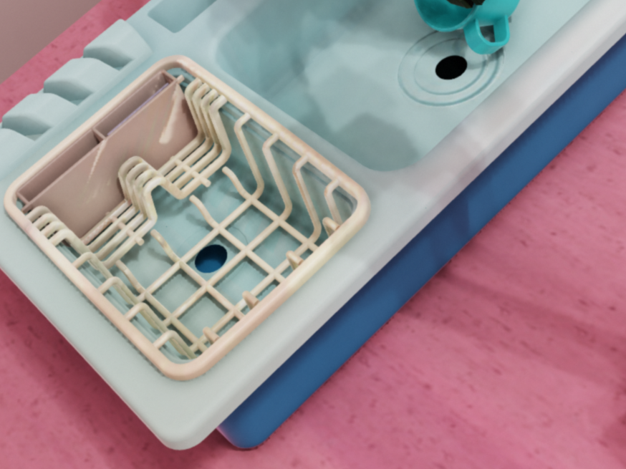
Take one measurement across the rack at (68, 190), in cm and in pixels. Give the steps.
Physical size ≈ 14.3 cm
Opposite edges: (89, 299), (275, 120)
Apparent size = √((275 - 89)² + (299 - 120)²) = 258 px
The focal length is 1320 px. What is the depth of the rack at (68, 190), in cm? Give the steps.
Depth = focal length × physical size / apparent size = 1320 × 14.3 / 258 = 73.2 cm
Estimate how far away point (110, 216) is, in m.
0.794
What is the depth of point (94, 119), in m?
0.796
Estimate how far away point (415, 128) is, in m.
0.799
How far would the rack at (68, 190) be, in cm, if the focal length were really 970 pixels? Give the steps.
Depth = focal length × physical size / apparent size = 970 × 14.3 / 258 = 53.8 cm
